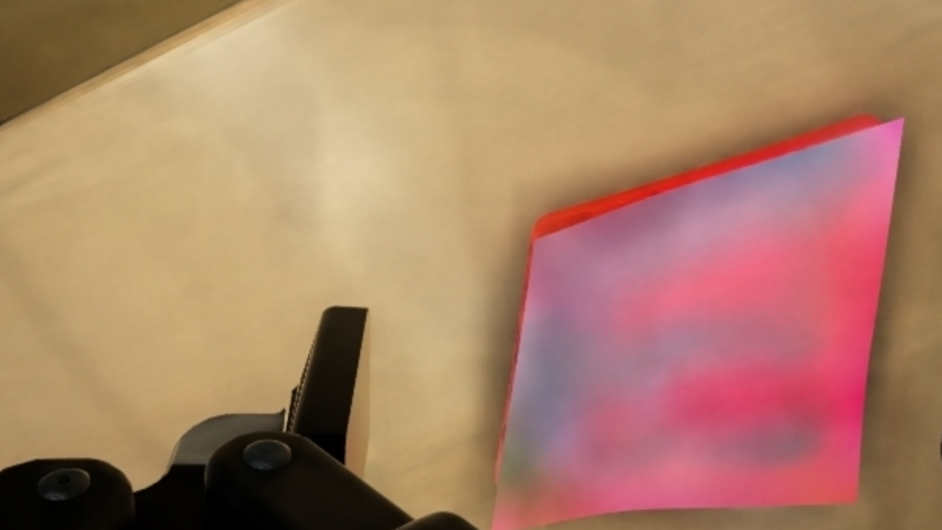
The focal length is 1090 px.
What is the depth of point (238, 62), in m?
0.175
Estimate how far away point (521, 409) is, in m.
0.186
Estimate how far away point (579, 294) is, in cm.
18.0
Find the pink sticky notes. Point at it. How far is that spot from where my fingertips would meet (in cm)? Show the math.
Where the fingertips would meet: pixel (651, 341), depth ≈ 16.9 cm
Pink sticky notes: pixel (757, 307), depth ≈ 18.3 cm
Forward = object depth − fingertip depth = 18.3 − 16.9 = 1.4 cm
Right of the fingertips ≈ 2.0 cm
Down from the fingertips ≈ -0.5 cm
Total distance = √(forward² + right² + down²) = √(1.4² + 2.0² + (-0.5)²) = 2.5 cm
